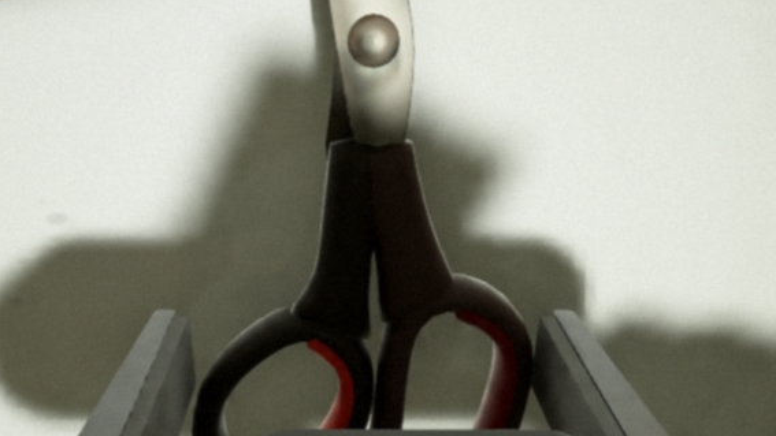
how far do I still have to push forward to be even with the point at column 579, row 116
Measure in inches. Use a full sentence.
Ignoring sideways offset, the point at column 579, row 116 is ahead of the fingertips along the approach axis by 2.3 inches.
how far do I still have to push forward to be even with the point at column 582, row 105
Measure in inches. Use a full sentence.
Ignoring sideways offset, the point at column 582, row 105 is ahead of the fingertips along the approach axis by 2.3 inches.
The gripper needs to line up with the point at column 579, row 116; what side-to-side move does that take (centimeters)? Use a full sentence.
The TCP must translate sideways to align with the point at column 579, row 116, by 6.2 centimeters to the right.
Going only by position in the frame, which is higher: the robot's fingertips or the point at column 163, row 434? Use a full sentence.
The robot's fingertips are higher in the frame.
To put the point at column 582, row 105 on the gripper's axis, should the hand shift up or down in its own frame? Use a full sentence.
In the end effector's frame, the vertical direction toward the point at column 582, row 105 is up.
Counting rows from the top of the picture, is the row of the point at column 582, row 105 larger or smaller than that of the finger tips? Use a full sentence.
The row number is smaller for the point at column 582, row 105.
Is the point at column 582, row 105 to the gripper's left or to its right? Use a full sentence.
Relative to the gripper, the point at column 582, row 105 is on the right.
